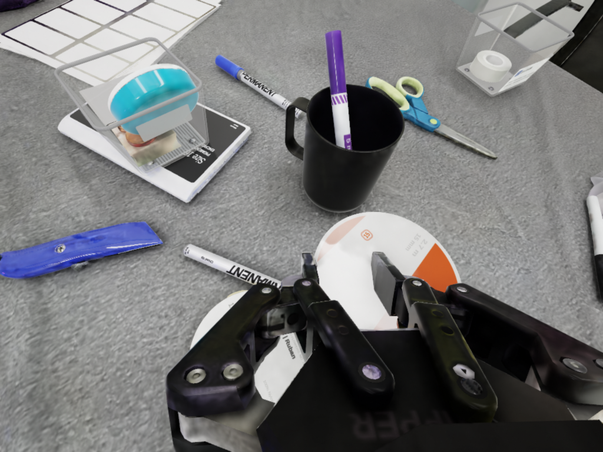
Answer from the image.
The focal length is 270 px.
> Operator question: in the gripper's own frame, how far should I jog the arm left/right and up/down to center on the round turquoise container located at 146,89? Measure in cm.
14.6 cm left, then 11.7 cm up
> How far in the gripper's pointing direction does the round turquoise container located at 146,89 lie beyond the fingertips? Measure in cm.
8.6 cm
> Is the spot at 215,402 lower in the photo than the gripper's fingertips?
Yes
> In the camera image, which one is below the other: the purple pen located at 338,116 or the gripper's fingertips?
The gripper's fingertips
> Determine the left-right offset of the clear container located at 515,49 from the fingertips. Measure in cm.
26.8 cm right
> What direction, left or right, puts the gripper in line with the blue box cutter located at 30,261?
Left
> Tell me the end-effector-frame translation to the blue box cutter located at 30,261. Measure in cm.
26.7 cm left, then 2.6 cm down, then 7.6 cm forward
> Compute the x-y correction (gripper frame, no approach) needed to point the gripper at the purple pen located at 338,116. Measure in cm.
1.0 cm right, then 9.8 cm up
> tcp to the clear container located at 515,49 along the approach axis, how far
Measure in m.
0.239 m
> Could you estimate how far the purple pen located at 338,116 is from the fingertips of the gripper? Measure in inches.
5.4 in
